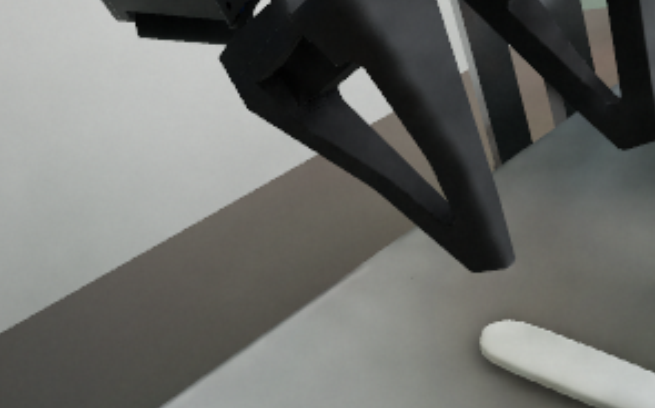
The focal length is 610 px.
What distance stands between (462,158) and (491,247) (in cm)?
2.5

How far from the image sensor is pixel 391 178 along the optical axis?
15.3cm

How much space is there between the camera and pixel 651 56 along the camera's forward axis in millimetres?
168

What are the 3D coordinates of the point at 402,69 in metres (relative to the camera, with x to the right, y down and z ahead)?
(0.015, -0.026, 0.118)

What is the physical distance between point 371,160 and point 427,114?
0.033 meters

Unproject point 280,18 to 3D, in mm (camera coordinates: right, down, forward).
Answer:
(-10, -41, 129)

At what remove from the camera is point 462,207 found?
0.458 ft

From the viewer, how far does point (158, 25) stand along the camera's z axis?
0.436 m

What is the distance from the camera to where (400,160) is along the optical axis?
0.157 meters

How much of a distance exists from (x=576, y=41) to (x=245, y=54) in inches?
27.21

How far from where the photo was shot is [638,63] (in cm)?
17.0

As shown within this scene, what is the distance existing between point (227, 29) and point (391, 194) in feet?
1.072

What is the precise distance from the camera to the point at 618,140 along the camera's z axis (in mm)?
188

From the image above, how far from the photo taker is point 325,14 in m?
0.116

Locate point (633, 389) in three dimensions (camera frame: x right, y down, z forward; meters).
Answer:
(0.113, 0.067, 0.232)

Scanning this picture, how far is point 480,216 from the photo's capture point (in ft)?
0.451

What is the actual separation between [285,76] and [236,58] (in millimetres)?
14
